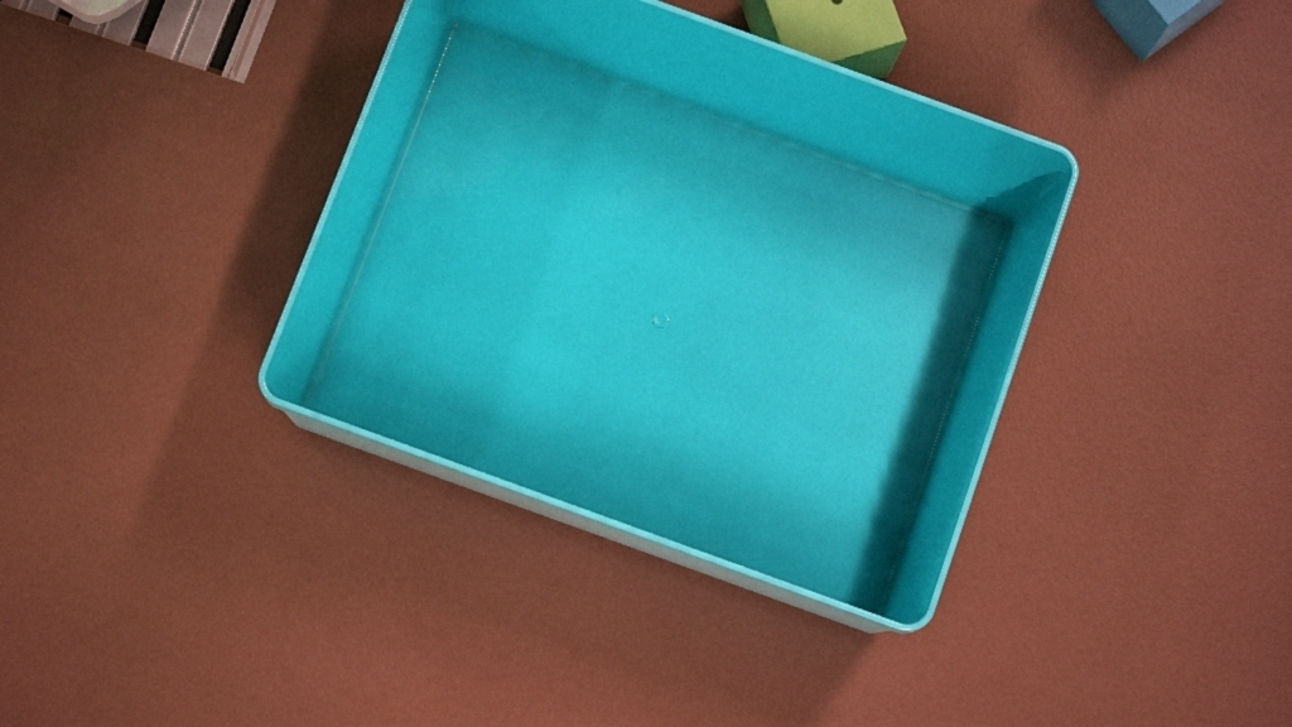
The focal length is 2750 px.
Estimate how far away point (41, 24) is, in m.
1.38
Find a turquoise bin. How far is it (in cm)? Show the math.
Pixel: (621, 293)
Edges: (340, 164), (1002, 403)
Size in the image = sqrt((1002 - 340)^2 + (403 - 164)^2) = 704 px
Actual size ≈ 33.2 cm
Distance = focal length * actual size / size in the image = 2750 * 33.2 / 704 = 129.7 cm
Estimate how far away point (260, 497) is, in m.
1.33
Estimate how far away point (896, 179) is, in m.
1.38
